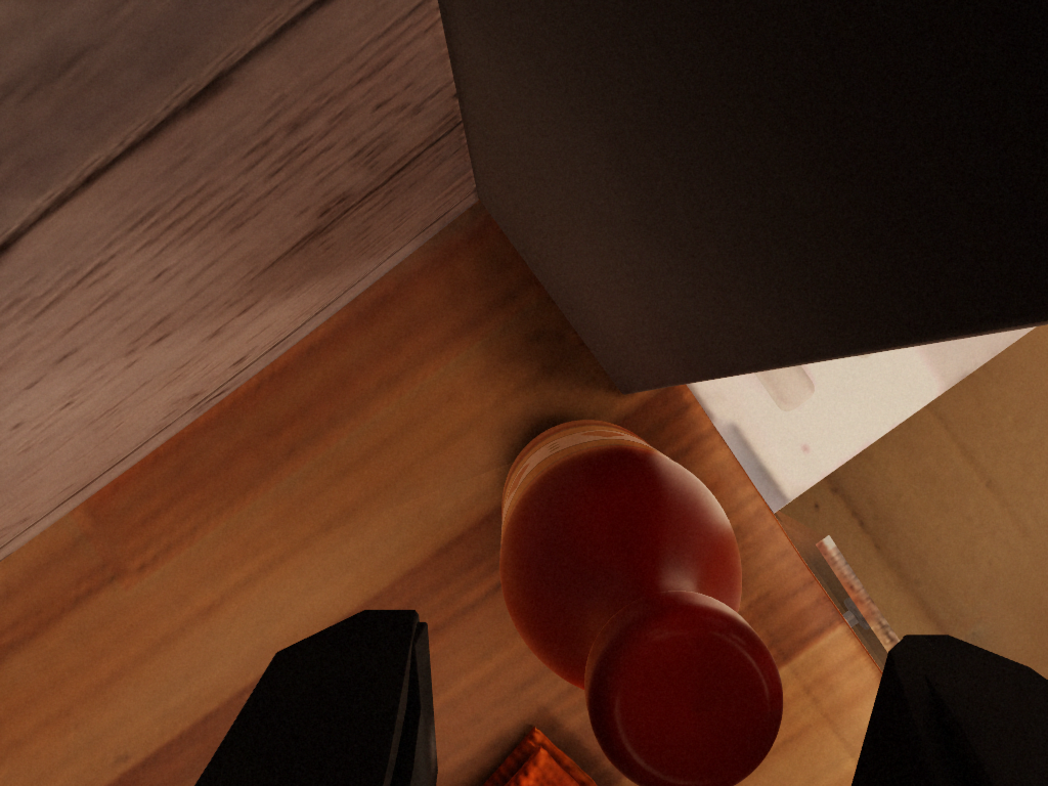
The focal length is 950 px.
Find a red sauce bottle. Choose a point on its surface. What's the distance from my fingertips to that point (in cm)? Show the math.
Where the fingertips would meet: at (640, 701), depth ≈ 9.0 cm
Red sauce bottle: at (622, 552), depth ≈ 10.4 cm
Ahead = object depth − fingertip depth = 10.4 − 9.0 = 1.4 cm
Right of the fingertips ≈ 0.0 cm
Down from the fingertips ≈ -1.2 cm
Straight-line distance = √(ahead² + right² + down²) = √(1.4² + 0.0² + (-1.2)²) = 1.8 cm
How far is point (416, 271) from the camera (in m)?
0.186
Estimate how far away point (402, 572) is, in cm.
18.8
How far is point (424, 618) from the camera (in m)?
0.189
